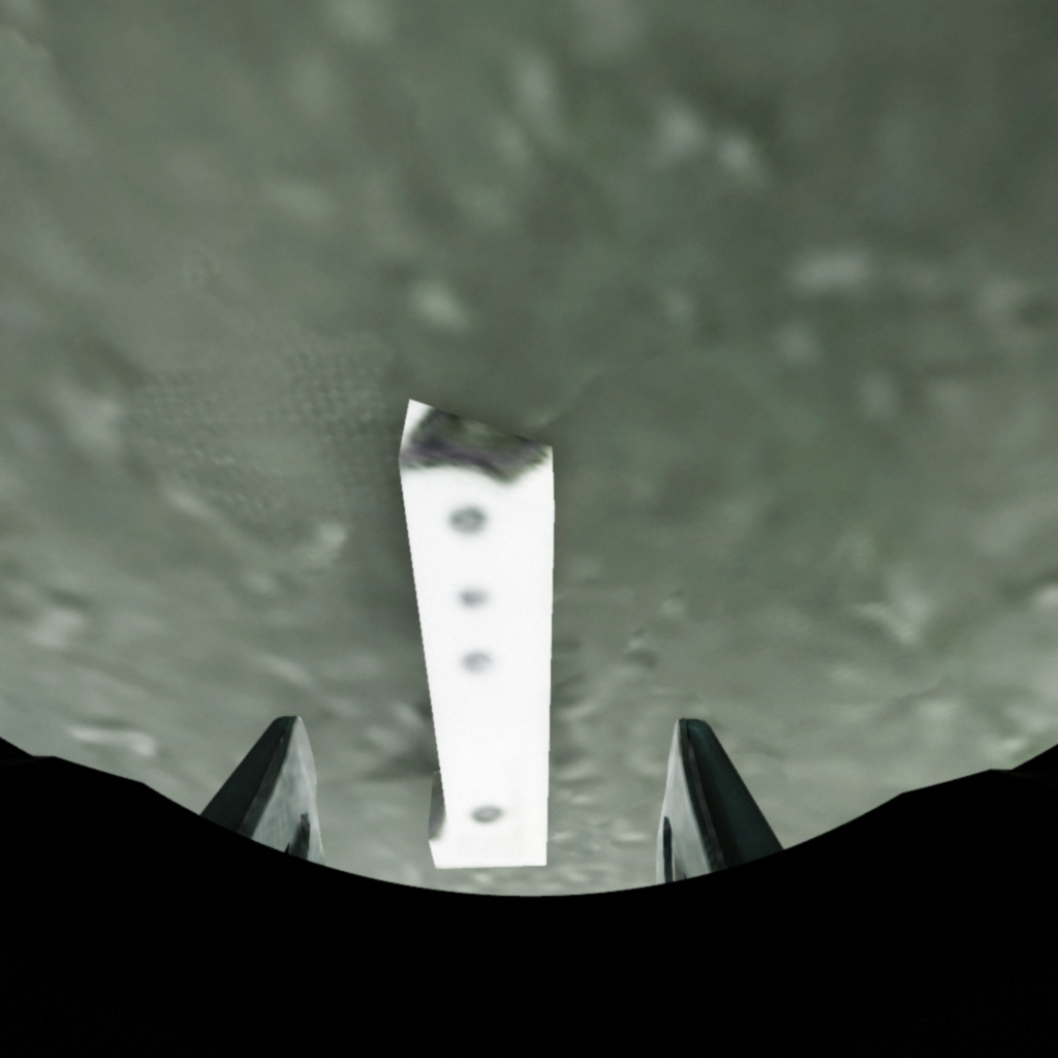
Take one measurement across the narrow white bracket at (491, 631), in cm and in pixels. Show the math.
Physical size ≈ 1.7 cm
Opposite edges: (422, 634), (551, 630)
Apparent size = sqrt((551 - 422)^2 + (634 - 630)^2) = 129 px
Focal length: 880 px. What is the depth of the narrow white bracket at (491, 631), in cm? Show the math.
Distance from the camera = focal length * physical size / apparent size = 880 * 1.7 / 129 = 11.6 cm
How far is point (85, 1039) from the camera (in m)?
0.015
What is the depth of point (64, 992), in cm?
1.5
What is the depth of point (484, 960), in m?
0.017
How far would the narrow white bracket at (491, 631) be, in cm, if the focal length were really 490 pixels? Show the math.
Distance from the camera = focal length * physical size / apparent size = 490 * 1.7 / 129 = 6.5 cm
